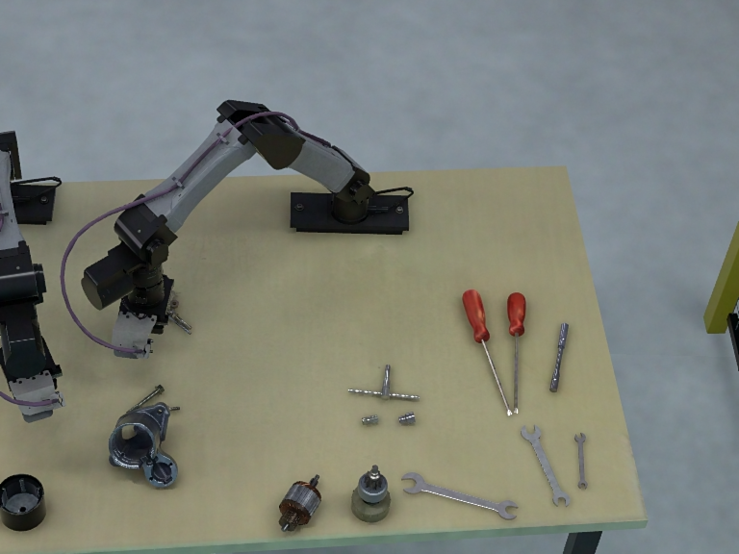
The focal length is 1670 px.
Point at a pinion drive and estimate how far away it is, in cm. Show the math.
Location: (369, 498)
Edges: (353, 493), (389, 493)
Size in pixels = 389 - 353 = 36 px
Physical size ≈ 5.6 cm
Distance = focal length * physical size / size in pixels = 1670 * 5.6 / 36 = 259.8 cm
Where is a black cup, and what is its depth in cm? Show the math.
Location: (25, 512)
Edges: (23, 474), (23, 530)
Size in pixels = 530 - 474 = 56 px
Physical size ≈ 8.4 cm
Distance = focal length * physical size / size in pixels = 1670 * 8.4 / 56 = 250.5 cm
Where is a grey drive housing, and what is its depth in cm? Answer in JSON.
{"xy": [155, 458], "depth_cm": 257.1}
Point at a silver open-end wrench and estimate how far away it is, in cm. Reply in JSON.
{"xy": [426, 489], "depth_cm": 260.9}
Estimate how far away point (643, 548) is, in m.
3.446
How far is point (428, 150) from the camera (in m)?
4.109
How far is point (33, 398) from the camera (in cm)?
240.9
